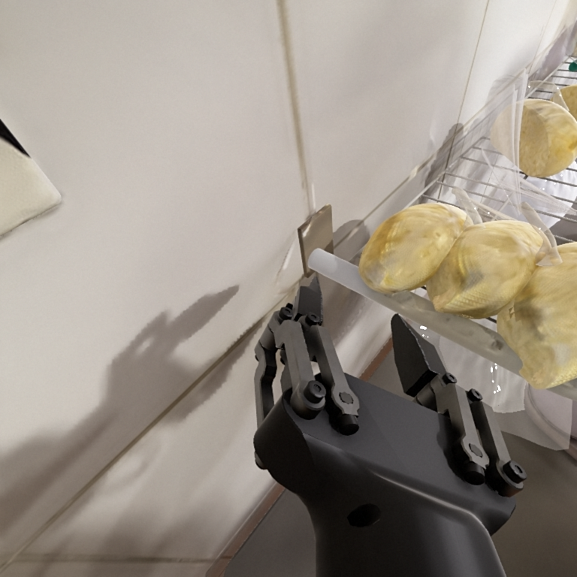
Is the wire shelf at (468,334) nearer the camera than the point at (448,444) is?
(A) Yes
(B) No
(B) No
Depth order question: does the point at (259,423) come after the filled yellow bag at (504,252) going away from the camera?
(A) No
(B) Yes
(A) No
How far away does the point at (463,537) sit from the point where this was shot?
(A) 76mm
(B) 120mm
(A) 76mm
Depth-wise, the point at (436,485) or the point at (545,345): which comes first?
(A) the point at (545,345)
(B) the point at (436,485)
(B) the point at (436,485)
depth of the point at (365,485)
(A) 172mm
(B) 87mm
(B) 87mm
